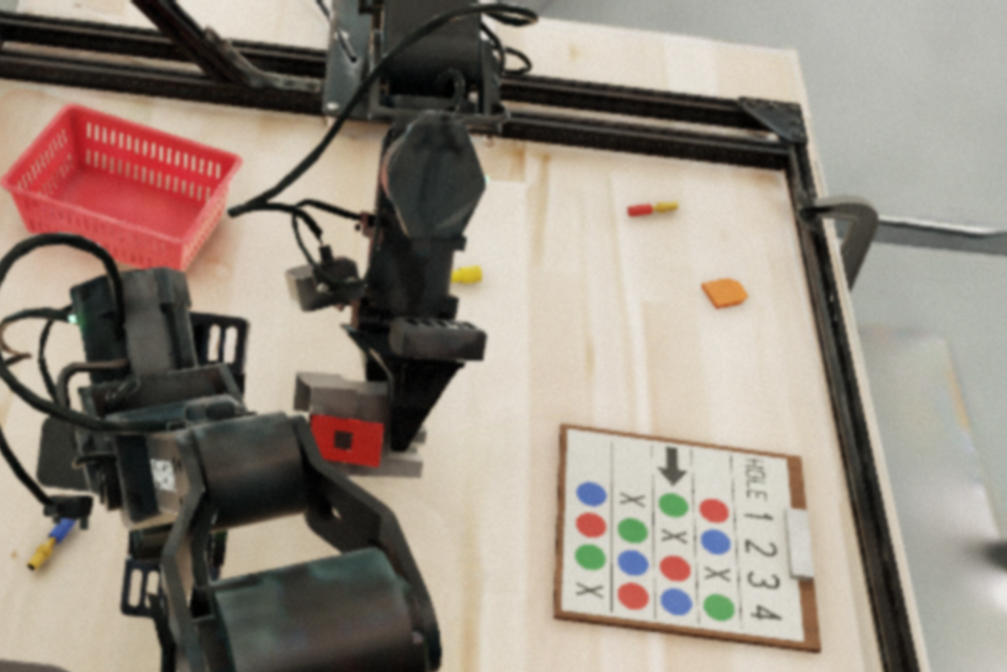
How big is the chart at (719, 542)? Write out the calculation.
Actual size ≈ 18.3 cm
Edges: (555, 521), (811, 554)
Size in the image = √((811 − 555)² + (554 − 521)²) = 258 px
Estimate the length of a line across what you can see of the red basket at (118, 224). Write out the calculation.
Actual size ≈ 15.7 cm
Edges: (18, 156), (217, 221)
Size in the image = √((217 − 18)² + (221 − 156)²) = 209 px
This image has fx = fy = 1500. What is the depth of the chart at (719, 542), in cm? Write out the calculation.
Depth = focal length × actual size ÷ size in the image = 1500 × 18.3 ÷ 258 = 106.4 cm
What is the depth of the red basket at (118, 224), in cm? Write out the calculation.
Depth = focal length × actual size ÷ size in the image = 1500 × 15.7 ÷ 209 = 112.7 cm
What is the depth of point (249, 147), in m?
1.285
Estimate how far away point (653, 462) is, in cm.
110.7
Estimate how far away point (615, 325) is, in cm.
120.4
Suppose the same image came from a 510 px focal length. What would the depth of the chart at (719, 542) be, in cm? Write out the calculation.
Depth = focal length × actual size ÷ size in the image = 510 × 18.3 ÷ 258 = 36.2 cm
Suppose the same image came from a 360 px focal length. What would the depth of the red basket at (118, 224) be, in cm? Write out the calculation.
Depth = focal length × actual size ÷ size in the image = 360 × 15.7 ÷ 209 = 27.0 cm
